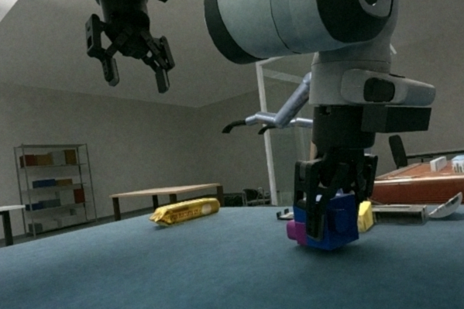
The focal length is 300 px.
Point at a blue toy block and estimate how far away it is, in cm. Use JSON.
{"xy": [342, 205], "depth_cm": 41.7}
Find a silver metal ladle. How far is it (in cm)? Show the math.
Location: (455, 204)
Edges: (432, 217), (462, 198)
Apparent size = sqrt((462 - 432)**2 + (217 - 198)**2) = 36 px
Physical size ~ 5.8 cm
Depth = focal length * physical size / apparent size = 300 * 5.8 / 36 = 48.3 cm
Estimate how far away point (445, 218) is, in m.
0.494
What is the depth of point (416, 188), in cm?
105.9
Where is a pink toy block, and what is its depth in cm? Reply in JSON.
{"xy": [298, 234], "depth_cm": 40.9}
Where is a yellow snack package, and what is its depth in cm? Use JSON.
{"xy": [209, 207], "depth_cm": 82.3}
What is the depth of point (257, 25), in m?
0.283
